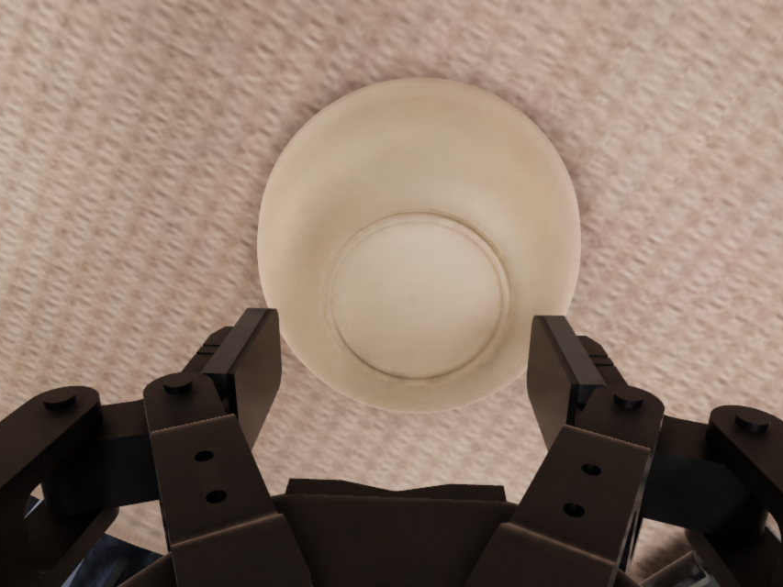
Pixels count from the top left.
Question: if the hand moves 100mm straight ahead, does it still fall short of pixel 269,129
Answer: no

Question: What advance is still needed to bring the fingertips level with pixel 35,222? [mm]
Answer: 79

Question: Shift the hand to face pixel 269,129: how much over and up or down? [mm]
Answer: left: 49; up: 45

Question: lateral offset of pixel 501,454 from the gripper fingers? [mm]
Answer: right: 40

Question: what sideways move puts the gripper in line with pixel 35,222? [mm]
Answer: left: 140

Question: Check the wrist cam and decide if the hand goes up or down to aim at pixel 501,454.
Answer: down

Question: In the direction the gripper is pointing, how far off is pixel 501,454? [mm]
Answer: 77

